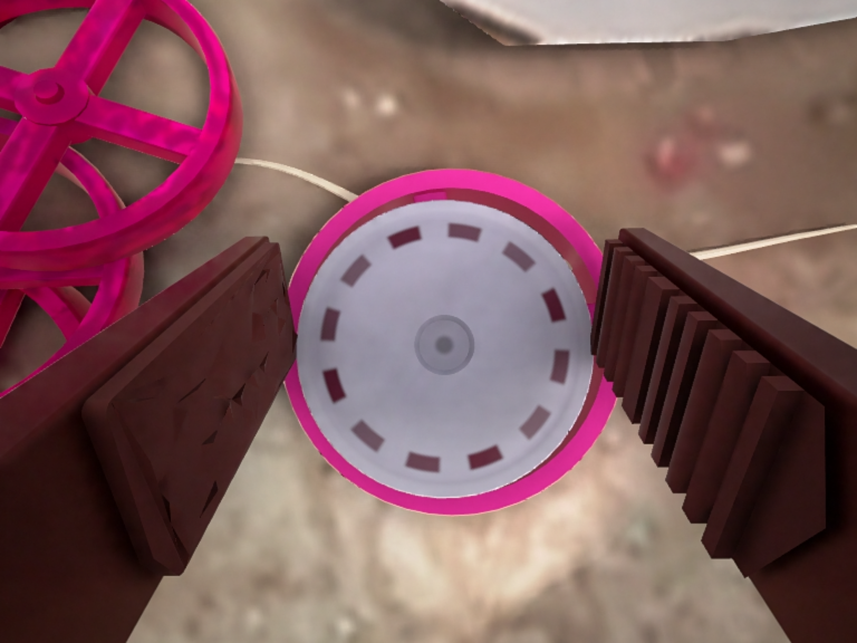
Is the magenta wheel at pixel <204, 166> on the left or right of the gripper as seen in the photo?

Left

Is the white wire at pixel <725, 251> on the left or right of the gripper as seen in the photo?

Right

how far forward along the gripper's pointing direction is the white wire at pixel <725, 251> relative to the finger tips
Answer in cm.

1.6 cm

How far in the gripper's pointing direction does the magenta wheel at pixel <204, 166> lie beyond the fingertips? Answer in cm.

1.5 cm

